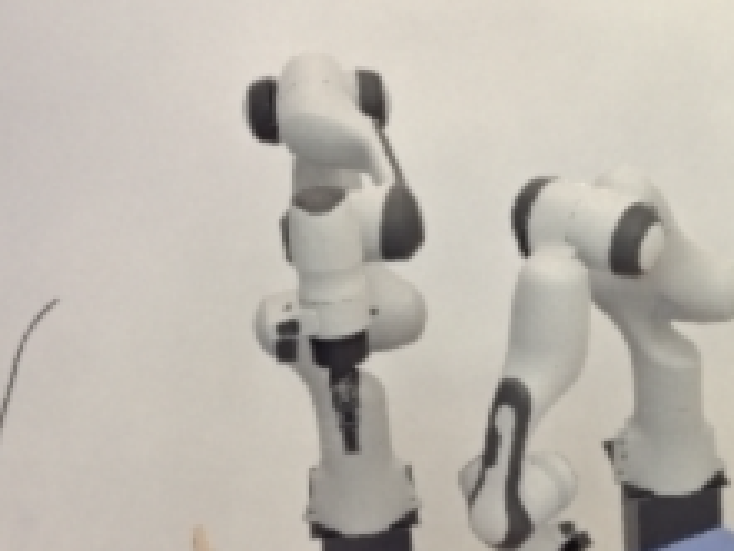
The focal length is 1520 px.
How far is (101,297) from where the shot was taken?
10.651 ft

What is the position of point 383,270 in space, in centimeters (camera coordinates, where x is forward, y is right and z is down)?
(231.1, 2.7, -0.7)

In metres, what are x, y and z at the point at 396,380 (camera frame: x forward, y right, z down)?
(3.335, 0.066, 0.228)

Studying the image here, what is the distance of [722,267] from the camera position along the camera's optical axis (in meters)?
2.250

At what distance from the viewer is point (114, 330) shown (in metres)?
3.271

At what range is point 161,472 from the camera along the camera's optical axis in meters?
3.383

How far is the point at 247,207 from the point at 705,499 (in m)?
1.232

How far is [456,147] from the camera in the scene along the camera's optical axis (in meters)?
3.170

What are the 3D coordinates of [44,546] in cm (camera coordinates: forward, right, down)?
(342.9, -69.0, 59.0)

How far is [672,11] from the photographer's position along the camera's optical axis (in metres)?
3.091

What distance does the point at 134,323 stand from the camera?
3.268 metres

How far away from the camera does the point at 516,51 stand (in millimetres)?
3108

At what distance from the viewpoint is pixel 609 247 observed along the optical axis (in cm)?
198.6

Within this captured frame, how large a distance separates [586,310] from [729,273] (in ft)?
1.149
